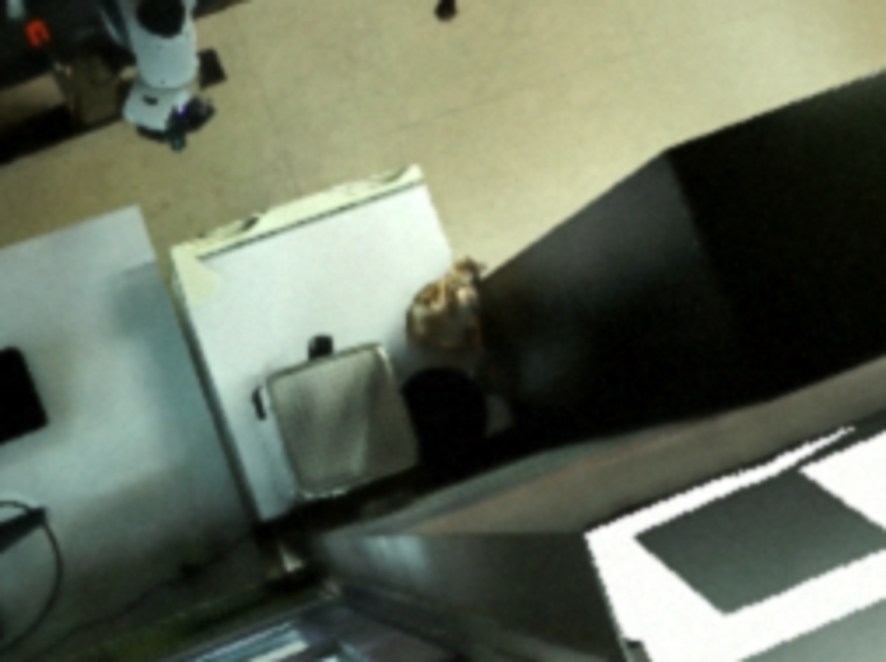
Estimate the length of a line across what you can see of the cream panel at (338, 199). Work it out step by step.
Actual size ≈ 44.5 cm
Endpoints: (188, 251), (420, 171)
Size in pixels = √((420 − 188)² + (251 − 171)²) = 245 px
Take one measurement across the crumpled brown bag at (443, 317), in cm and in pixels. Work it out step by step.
Actual size ≈ 13.8 cm
Endpoints: (440, 346), (448, 270)
Size in pixels = √((448 − 440)² + (346 − 270)²) = 76 px
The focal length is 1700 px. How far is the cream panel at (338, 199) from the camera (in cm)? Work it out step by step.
Depth = focal length × actual size ÷ size in pixels = 1700 × 44.5 ÷ 245 = 308.8 cm
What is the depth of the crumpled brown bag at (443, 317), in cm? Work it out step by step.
Depth = focal length × actual size ÷ size in pixels = 1700 × 13.8 ÷ 76 = 308.7 cm
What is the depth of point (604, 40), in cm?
411.4
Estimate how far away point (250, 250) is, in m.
3.033
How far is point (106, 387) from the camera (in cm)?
307.8
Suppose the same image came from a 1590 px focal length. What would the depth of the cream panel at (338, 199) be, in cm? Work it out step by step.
Depth = focal length × actual size ÷ size in pixels = 1590 × 44.5 ÷ 245 = 288.8 cm
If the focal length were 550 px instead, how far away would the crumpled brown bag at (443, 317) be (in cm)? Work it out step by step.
Depth = focal length × actual size ÷ size in pixels = 550 × 13.8 ÷ 76 = 99.9 cm
